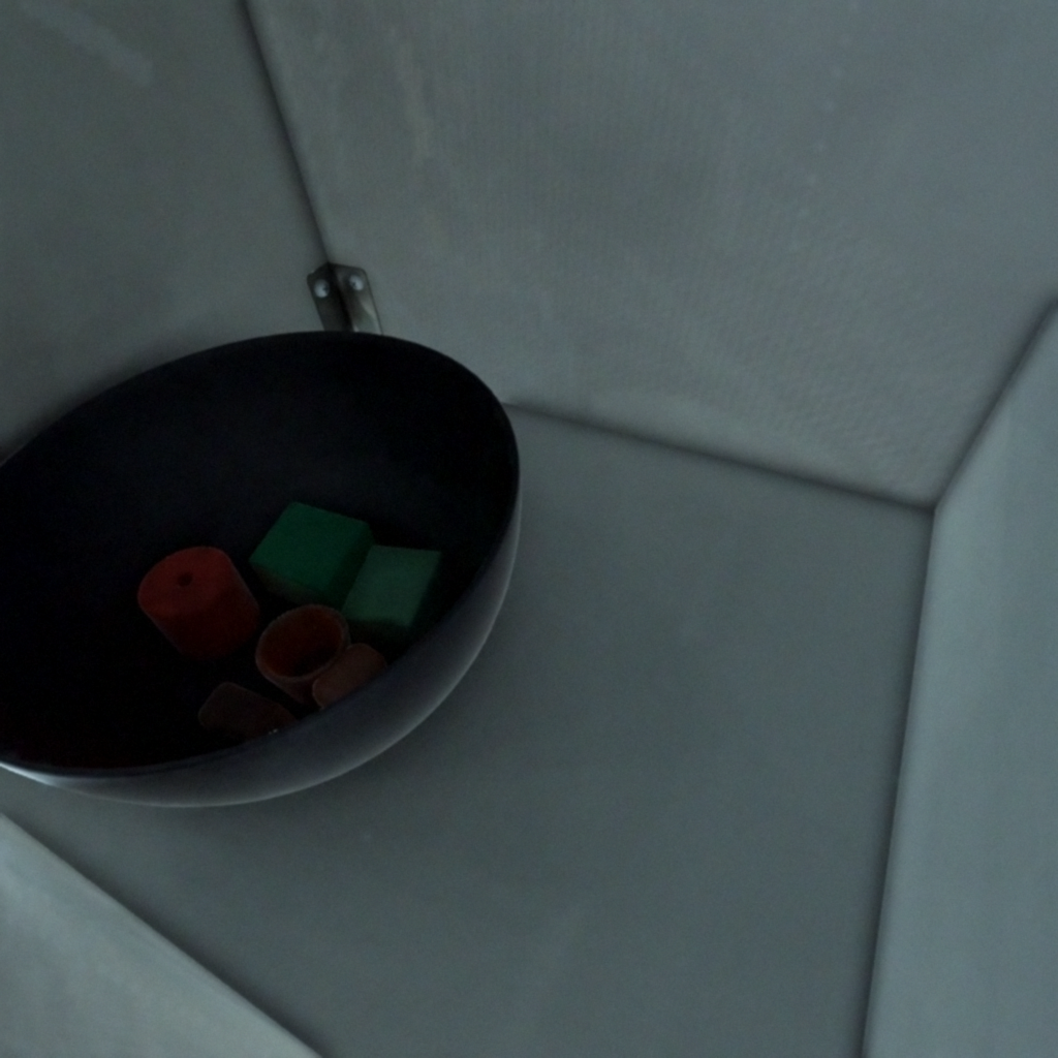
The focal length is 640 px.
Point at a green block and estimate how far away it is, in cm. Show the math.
Pixel: (400, 604)
Edge pixels: (376, 645), (416, 549)
Apparent size = sqrt((416 - 376)^2 + (645 - 549)^2) = 104 px
True size: about 3.5 cm
Depth = focal length * true size / apparent size = 640 * 3.5 / 104 = 21.5 cm
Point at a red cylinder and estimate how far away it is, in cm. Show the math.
Pixel: (216, 623)
Edge pixels: (167, 557), (231, 652)
Apparent size = sqrt((231 - 167)^2 + (652 - 557)^2) = 115 px
True size: about 3.9 cm
Depth = focal length * true size / apparent size = 640 * 3.9 / 115 = 21.7 cm
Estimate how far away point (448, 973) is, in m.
0.159
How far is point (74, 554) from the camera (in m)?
0.216
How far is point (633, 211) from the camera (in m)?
0.217
